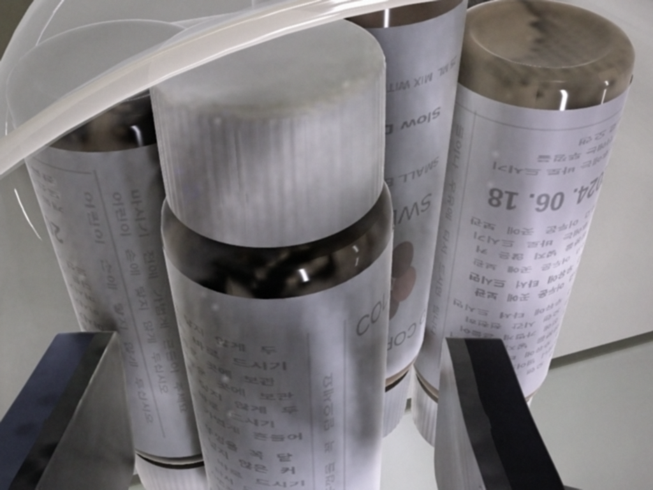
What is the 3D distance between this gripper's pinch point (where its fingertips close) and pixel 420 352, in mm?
33

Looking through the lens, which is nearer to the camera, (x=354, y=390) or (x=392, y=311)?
(x=354, y=390)

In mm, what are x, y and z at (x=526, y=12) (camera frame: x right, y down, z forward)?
(26, -30, 102)

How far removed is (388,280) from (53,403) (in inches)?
1.46

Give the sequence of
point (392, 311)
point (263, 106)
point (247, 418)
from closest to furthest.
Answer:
point (263, 106), point (247, 418), point (392, 311)

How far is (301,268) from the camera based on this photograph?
7.0 cm

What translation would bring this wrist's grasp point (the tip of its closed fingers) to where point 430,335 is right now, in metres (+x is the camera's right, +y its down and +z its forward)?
(0.022, -0.005, 0.020)

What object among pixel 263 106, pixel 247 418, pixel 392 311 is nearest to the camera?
pixel 263 106

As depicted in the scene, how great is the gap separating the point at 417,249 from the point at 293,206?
0.037 meters

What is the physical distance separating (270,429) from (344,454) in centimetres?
1.1

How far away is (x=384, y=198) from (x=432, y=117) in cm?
1.6

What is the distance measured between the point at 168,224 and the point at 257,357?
16 mm

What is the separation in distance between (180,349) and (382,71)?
0.050m

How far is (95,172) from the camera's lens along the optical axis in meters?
0.081

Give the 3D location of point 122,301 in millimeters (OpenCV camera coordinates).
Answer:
(-25, 7, 94)

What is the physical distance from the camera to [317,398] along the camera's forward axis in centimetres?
8.2

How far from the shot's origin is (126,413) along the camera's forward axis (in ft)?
0.330

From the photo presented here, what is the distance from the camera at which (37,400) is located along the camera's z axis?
82 millimetres

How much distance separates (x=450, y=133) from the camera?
96mm

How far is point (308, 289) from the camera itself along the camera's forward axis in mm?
72

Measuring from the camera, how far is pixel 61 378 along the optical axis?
8.6 centimetres

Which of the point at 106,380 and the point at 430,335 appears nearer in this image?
the point at 106,380

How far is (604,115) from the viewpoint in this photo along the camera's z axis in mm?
92

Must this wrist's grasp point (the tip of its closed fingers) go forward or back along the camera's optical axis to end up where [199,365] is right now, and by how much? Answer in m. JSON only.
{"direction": "back", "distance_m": 0.020}

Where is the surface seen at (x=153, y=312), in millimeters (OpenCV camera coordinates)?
(-21, 8, 95)

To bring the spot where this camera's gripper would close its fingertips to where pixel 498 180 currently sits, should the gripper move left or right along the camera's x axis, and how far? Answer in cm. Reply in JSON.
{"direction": "right", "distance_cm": 2.7}

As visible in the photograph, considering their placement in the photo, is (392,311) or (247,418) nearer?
(247,418)
